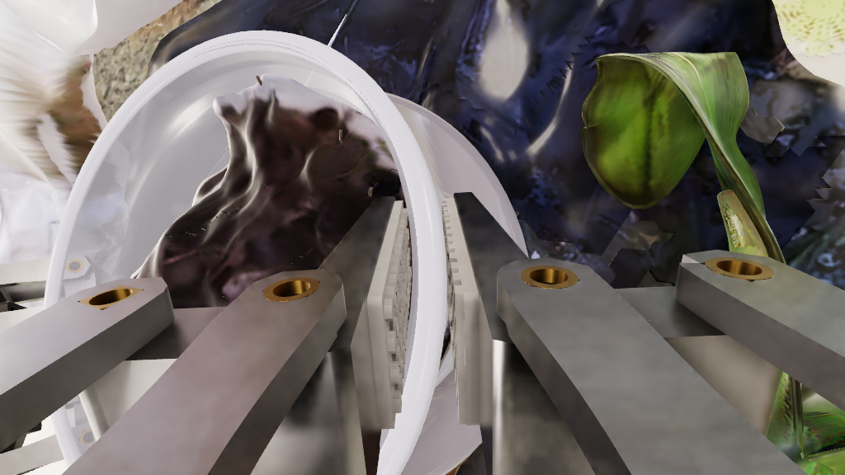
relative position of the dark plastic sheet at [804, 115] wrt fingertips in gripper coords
16.0 cm right / 2.7 cm up / 8.8 cm forward
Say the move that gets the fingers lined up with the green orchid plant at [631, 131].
8.2 cm right / 2.1 cm up
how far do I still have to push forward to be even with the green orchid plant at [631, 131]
about 7.4 cm
